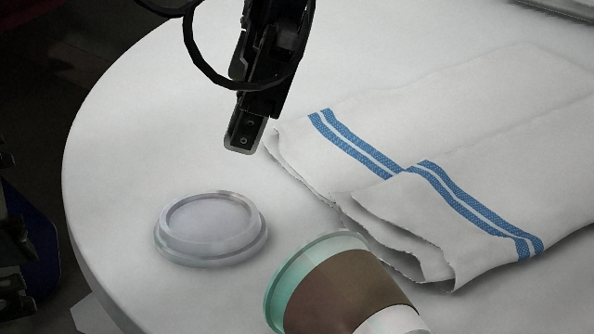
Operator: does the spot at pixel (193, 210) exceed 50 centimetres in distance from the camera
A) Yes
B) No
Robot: A)
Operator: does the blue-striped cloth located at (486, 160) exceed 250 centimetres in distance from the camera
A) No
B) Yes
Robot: A)
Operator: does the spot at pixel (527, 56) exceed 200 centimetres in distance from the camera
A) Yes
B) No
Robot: B)
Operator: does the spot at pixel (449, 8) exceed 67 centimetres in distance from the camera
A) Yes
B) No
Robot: A)
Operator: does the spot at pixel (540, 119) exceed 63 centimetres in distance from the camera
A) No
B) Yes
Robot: B)
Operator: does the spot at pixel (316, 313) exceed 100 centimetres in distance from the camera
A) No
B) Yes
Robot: A)
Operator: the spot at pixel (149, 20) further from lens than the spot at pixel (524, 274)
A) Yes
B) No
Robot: A)
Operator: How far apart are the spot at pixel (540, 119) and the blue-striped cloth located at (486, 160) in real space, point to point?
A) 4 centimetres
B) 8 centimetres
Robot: B)
